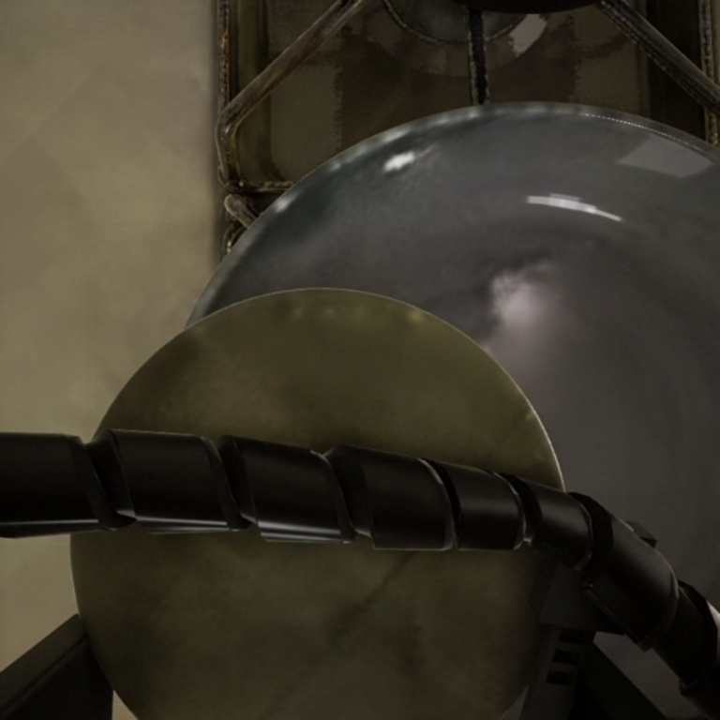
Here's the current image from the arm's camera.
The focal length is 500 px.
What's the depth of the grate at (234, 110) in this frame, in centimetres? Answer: ~18.7 cm
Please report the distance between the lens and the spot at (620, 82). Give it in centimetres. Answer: ~24.5 cm
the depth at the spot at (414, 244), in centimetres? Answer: ~17.4 cm
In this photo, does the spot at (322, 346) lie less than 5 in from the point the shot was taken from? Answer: yep
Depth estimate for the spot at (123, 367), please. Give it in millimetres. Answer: ~219 mm
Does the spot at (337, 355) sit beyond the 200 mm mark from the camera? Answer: nope
